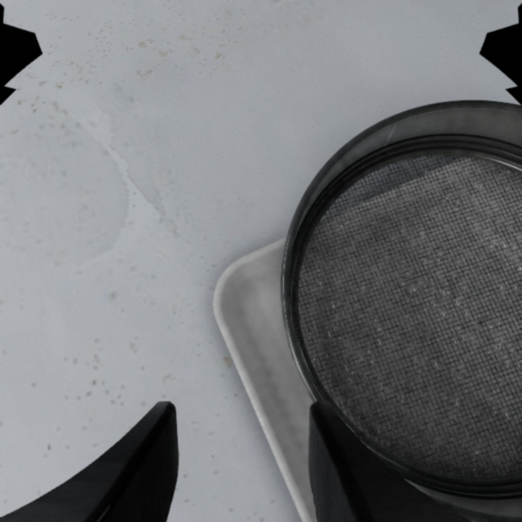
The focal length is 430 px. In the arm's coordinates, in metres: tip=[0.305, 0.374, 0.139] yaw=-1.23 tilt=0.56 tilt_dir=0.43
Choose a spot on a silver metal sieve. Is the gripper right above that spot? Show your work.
Silver metal sieve: pixel (370, 150)
Where the gripper would land: (262, 419)
Error right in the picture ≈ 0.064 m
Error up in the picture ≈ 0.148 m
Picture right, in the arm's axes = (cos(yaw), sin(yaw)) = (cos(-1.23), sin(-1.23)) = (0.334, -0.942)
Picture up, in the arm's axes = (-sin(yaw), cos(yaw)) = (0.942, 0.334)
Move = error right × picture right + error up × picture up = 0.064 × (0.334, -0.942) + 0.148 × (0.942, 0.334) = (0.161, -0.011) m
Goal = tip + move = (0.305, 0.374) + (0.161, -0.011) = (0.466, 0.363) m
Distance to move = √(0.161² + (-0.011)²) = 0.161 m
Lined up (within 0.02 m)? 0.161 ≥ 0.02, so no
